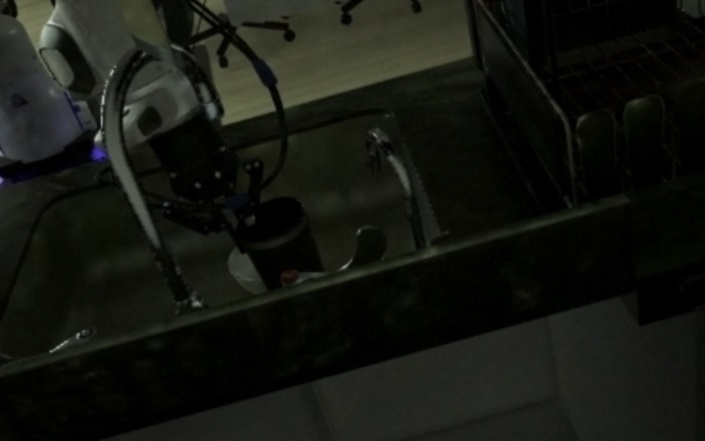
which of the faucet spout located at x=130, y=184 and pixel x=305, y=169 does the camera see from farther away Pixel x=305, y=169.
depth of pixel x=360, y=240 28.5 inches.
What distance is pixel x=154, y=99 from the camera at? 32.8 inches.
Does pixel x=348, y=113 fall at a range of less than 110 inches from the camera? Yes.
Estimate the real-world distance between pixel x=449, y=409 and the faucet spout located at x=130, y=184. 42.8 inches.
For this image, determine the depth of pixel x=449, y=409. 63.4 inches.
distance from camera to pixel x=341, y=122? 46.6 inches.
What is the Euclidean distance between pixel x=348, y=113 and pixel x=341, y=122? 0.6 inches.
